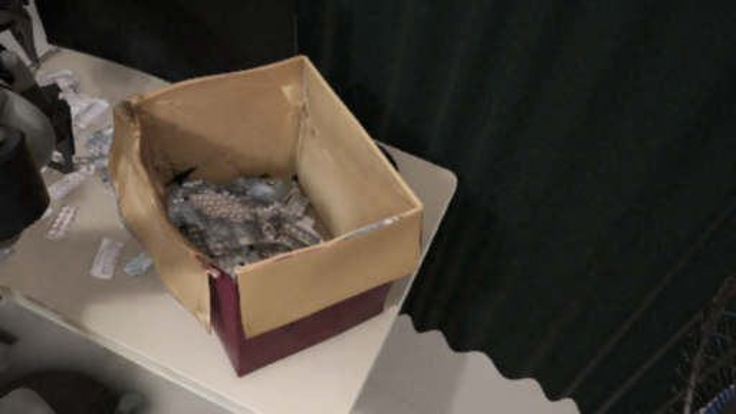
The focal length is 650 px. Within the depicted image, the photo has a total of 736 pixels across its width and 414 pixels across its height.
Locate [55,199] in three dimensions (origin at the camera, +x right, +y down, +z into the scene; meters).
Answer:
(-0.591, -0.015, 1.222)

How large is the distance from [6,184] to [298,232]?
749 millimetres

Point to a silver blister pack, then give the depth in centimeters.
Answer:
(53, 232), 117.1 centimeters

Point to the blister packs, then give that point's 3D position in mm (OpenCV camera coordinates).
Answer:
(269, 207), at (-185, 1, 1215)

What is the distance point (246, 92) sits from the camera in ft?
3.589

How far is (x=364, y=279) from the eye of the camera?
93.6 cm

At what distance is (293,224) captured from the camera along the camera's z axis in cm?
121.6

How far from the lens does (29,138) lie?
1.755 feet

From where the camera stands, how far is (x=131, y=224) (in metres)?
0.996

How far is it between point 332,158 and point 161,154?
29.1 cm

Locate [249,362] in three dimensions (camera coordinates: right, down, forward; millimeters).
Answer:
(-187, 246, 1019)

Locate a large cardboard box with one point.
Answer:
(265, 324)

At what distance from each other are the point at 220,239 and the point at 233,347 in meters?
0.190

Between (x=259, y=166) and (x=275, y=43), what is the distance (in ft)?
0.806

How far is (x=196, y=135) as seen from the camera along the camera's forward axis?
1.110 m

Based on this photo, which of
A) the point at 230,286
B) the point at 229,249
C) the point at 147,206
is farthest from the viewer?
the point at 229,249

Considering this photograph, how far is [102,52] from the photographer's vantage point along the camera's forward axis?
1361 millimetres

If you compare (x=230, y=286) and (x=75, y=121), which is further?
(x=75, y=121)

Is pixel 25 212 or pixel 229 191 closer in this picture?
pixel 25 212

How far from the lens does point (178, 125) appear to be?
1077mm
